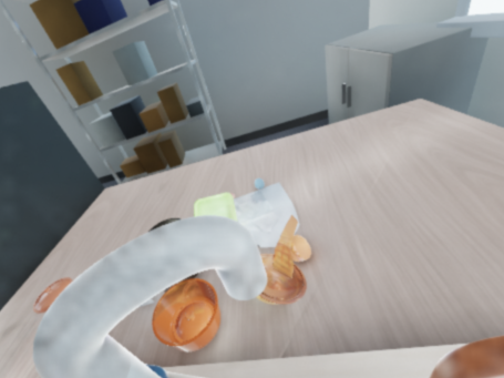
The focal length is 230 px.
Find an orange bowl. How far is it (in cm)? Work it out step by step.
Position in the image: (182, 296)
Edges: (159, 299), (218, 328)
Span in pixels = sqrt((218 - 159)^2 + (328 - 299)^2) = 66 px
Actual span: about 9.3 cm
Distance from the camera = focal length * actual span / span in pixels = 230 * 9.3 / 66 = 32.4 cm
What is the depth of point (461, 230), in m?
0.32
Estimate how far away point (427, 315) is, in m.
0.26
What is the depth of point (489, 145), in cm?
42.8
